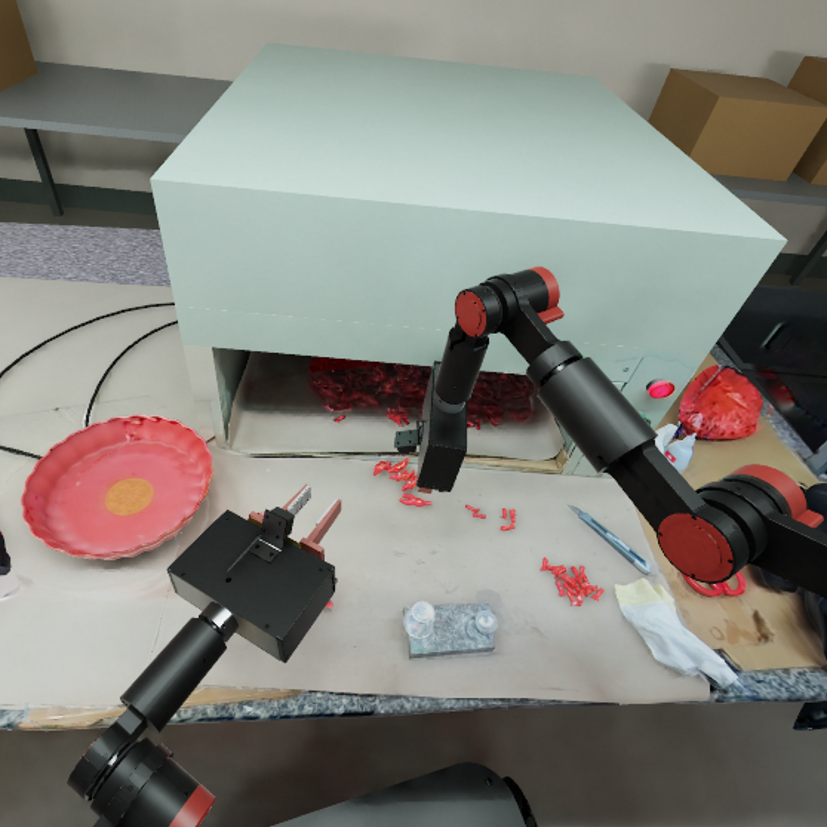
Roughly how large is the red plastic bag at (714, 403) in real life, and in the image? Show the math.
Actual size ≈ 16.2 cm
Endpoints: (680, 403), (763, 403)
Size in the image = 763 - 680 = 83 px
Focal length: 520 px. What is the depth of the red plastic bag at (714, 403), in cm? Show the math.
Depth = focal length * actual size / size in the image = 520 * 16.2 / 83 = 101.5 cm
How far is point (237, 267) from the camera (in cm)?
62.3
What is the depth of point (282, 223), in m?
0.581
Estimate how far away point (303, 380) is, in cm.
97.1
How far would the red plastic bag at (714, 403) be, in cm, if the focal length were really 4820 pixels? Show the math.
Depth = focal length * actual size / size in the image = 4820 * 16.2 / 83 = 940.8 cm
